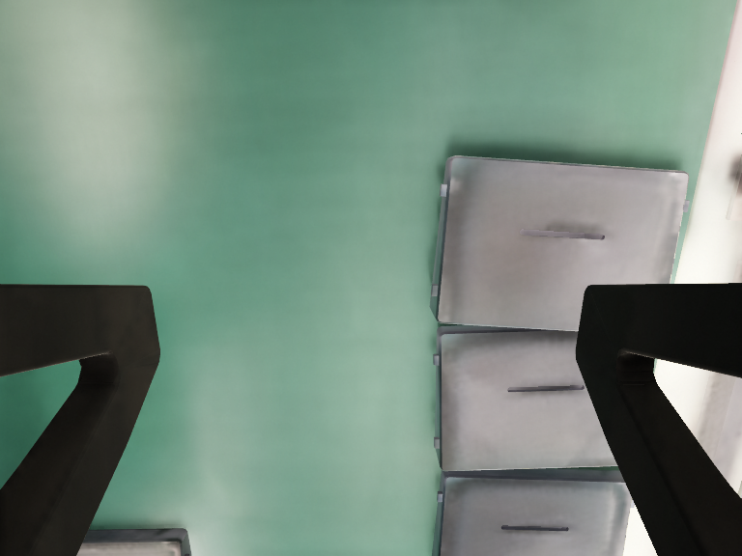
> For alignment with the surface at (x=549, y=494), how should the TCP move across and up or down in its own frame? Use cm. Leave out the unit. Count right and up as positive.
[+7.4, -11.7]
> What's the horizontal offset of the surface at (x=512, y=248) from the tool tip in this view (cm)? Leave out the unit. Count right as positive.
+4.7
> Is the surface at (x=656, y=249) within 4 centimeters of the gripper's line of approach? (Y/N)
N
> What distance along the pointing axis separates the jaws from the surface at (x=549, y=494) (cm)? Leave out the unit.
8.4
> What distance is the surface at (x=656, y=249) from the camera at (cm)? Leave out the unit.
17.1
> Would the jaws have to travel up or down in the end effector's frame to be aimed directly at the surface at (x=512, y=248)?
down
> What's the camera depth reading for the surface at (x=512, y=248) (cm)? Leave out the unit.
17.0
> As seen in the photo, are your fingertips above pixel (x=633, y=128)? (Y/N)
N
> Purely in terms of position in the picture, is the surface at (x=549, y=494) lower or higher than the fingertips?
lower
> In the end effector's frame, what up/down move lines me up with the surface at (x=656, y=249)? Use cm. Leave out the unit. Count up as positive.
-1.1
